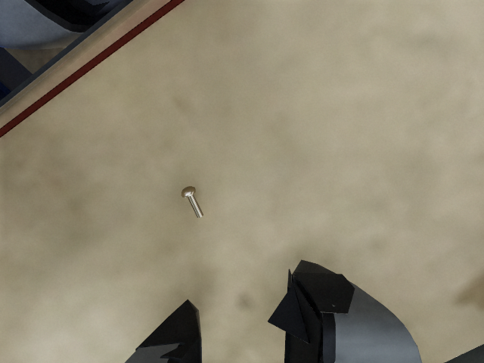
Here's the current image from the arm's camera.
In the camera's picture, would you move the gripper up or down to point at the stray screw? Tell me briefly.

Up from the camera's view.

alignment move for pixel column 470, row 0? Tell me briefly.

Just 0.065 m to the right and 0.091 m up.

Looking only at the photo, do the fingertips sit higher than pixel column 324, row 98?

No.

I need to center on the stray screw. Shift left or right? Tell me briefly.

Left, that's it.

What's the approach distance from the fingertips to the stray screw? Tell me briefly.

Roughly 0.026 m ahead of the tips.

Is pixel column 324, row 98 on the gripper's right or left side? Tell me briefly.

Should be right.

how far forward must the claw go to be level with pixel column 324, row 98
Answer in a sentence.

I'd say 0.027 m.

